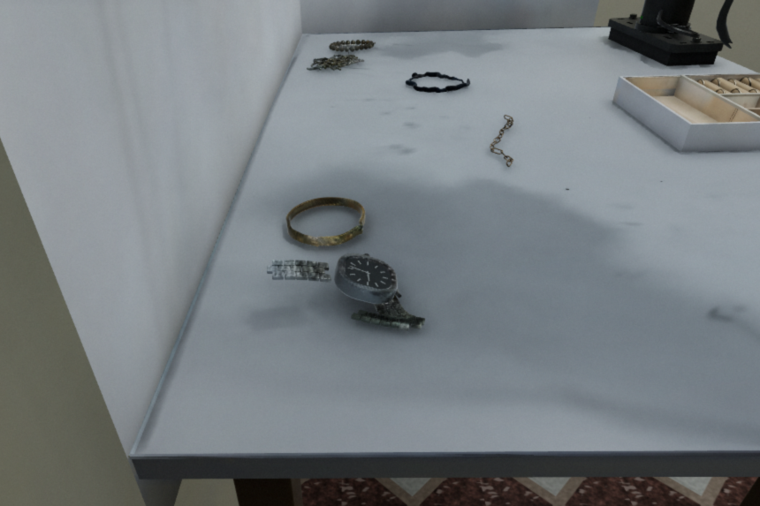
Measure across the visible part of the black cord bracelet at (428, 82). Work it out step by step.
Actual size ≈ 7.9 cm
Edge pixels: (405, 82), (469, 82)
Apparent size = 469 − 405 = 64 px
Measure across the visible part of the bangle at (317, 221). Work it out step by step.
Actual size ≈ 5.6 cm
Edge pixels: (286, 225), (364, 217)
Apparent size = √((364 − 286)² + (225 − 217)²) = 78 px
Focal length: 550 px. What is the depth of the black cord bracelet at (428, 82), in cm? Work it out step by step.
Distance from the camera = focal length × actual size / apparent size = 550 × 7.9 / 64 = 67.9 cm
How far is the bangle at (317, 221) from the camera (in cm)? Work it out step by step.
Distance from the camera = focal length × actual size / apparent size = 550 × 5.6 / 78 = 39.5 cm
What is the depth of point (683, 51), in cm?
71.5
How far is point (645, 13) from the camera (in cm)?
77.7
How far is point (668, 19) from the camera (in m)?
0.757
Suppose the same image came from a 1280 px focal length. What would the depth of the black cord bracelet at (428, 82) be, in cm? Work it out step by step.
Distance from the camera = focal length × actual size / apparent size = 1280 × 7.9 / 64 = 158.0 cm
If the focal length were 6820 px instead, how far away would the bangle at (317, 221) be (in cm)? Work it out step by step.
Distance from the camera = focal length × actual size / apparent size = 6820 × 5.6 / 78 = 489.6 cm
